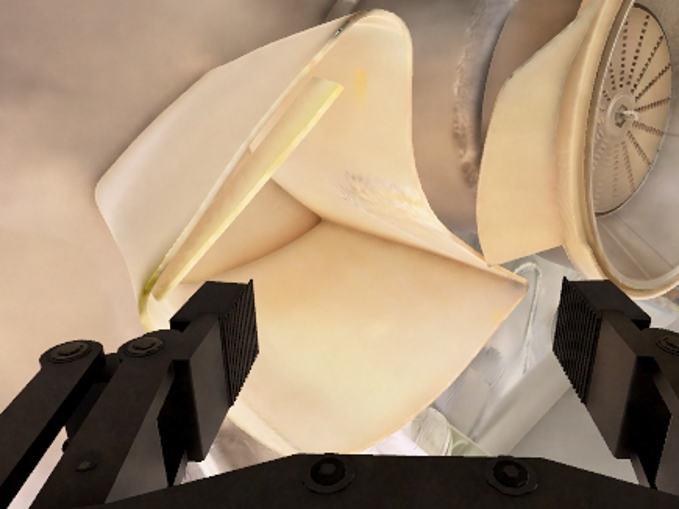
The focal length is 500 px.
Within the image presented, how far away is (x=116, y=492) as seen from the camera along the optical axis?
0.05 meters

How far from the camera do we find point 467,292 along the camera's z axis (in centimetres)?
28.3

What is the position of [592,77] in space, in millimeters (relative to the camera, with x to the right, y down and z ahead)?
(102, -71, 188)

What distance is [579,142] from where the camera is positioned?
196 mm

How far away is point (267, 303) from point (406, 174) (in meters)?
0.16

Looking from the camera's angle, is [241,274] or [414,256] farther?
[241,274]

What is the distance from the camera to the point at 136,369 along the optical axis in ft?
0.23

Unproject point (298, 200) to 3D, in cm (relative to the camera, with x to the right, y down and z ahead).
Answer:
(-3.1, -4.3, 39.7)

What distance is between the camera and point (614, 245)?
26.9cm

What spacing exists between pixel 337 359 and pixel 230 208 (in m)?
0.14

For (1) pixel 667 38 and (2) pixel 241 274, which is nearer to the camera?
(1) pixel 667 38

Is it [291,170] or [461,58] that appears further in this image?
[291,170]

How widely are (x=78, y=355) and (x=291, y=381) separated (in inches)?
8.21

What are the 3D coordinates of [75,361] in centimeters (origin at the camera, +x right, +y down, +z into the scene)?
(-3.6, 1.5, 7.3)

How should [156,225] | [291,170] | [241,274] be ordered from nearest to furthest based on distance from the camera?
[156,225]
[291,170]
[241,274]

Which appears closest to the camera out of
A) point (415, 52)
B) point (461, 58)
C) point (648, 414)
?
point (648, 414)

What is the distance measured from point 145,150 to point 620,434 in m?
0.27

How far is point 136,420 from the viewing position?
2.38 inches

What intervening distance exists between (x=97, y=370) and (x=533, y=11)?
0.23 meters

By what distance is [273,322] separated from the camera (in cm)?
32.3

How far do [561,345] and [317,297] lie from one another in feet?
0.81

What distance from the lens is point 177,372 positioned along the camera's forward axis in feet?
0.24

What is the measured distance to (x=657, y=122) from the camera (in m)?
0.29
